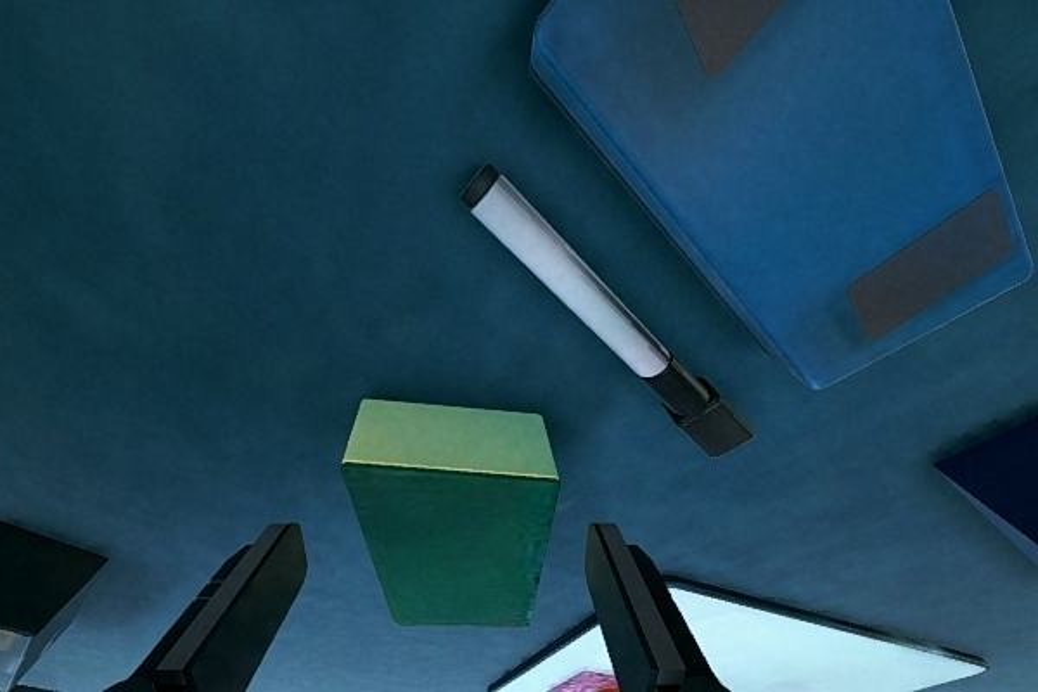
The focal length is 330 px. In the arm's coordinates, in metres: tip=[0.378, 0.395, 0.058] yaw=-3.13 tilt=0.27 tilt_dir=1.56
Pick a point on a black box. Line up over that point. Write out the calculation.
Black box: at (44, 583)
Going straight down, the gripper lands at: (448, 520)
Offset right in the picture: about -0.193 m
Offset up in the picture: about -0.070 m
Picture right, in the arm's axes = (cos(yaw), sin(yaw)) = (cos(-3.13), sin(-3.13)) = (-1.000, -0.012)
Picture up, in the arm's axes = (-sin(yaw), cos(yaw)) = (0.012, -1.000)
Move = offset right * picture right + offset up * picture up = -0.193 * (-1.000, -0.012) + (-0.070) * (0.012, -1.000) = (0.192, 0.072) m
New position = tip + move = (0.378, 0.395) + (0.192, 0.072) = (0.570, 0.467) m
Length of the move = sqrt(0.192^2 + 0.072^2) = 0.205 m
Lined up before moving (within 0.02 m)? 0.205 >= 0.02, so no
